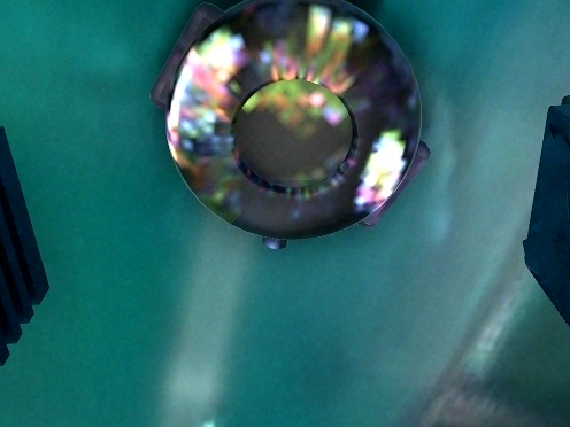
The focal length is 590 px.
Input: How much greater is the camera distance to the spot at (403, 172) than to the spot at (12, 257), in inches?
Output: 1.3 in
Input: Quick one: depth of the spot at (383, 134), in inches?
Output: 4.0 in
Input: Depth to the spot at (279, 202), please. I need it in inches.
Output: 4.2 in
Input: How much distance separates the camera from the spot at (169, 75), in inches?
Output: 3.9 in
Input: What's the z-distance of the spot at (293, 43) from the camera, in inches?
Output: 3.7 in
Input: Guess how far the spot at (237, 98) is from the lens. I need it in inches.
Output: 3.8 in
